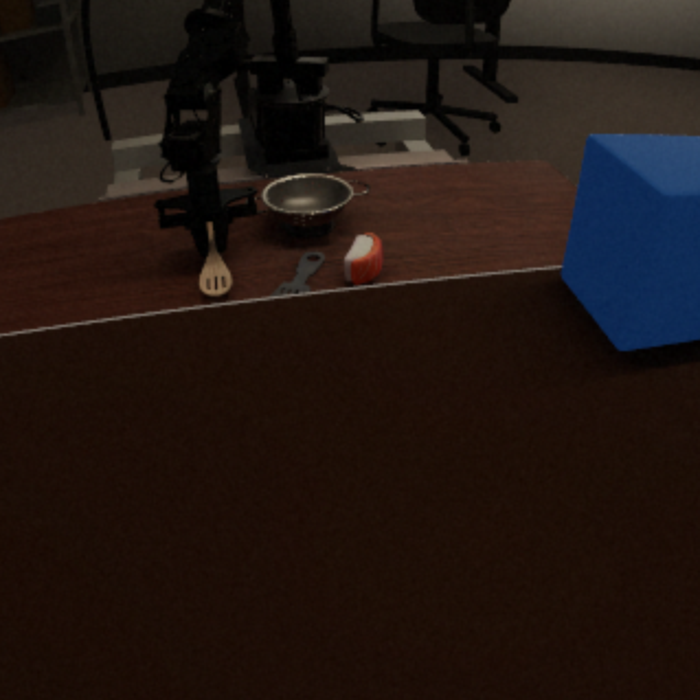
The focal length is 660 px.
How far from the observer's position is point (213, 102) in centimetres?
54.7

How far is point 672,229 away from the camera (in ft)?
1.120

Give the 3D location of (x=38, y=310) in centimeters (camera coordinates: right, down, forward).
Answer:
(-29.9, -4.0, 59.1)

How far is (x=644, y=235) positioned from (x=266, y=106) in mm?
608

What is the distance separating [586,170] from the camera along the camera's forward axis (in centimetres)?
39.9

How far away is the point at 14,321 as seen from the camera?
578 mm

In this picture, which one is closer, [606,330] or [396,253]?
[606,330]

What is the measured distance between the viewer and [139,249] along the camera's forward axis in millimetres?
677

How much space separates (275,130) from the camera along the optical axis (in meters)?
0.850

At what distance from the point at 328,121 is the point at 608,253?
28.84 inches

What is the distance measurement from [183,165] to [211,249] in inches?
4.43

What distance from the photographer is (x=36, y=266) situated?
654 mm

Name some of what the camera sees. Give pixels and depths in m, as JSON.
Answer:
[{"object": "blue box", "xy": [630, 251], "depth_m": 0.366}, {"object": "silver colander", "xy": [314, 218], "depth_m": 0.661}]

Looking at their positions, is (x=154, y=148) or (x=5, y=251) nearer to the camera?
(x=5, y=251)

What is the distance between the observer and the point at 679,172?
351 mm

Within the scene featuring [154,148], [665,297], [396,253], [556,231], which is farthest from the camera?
[154,148]

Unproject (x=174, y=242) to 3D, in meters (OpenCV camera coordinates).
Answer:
(-0.186, -0.116, 0.686)

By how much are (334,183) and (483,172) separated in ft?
0.750
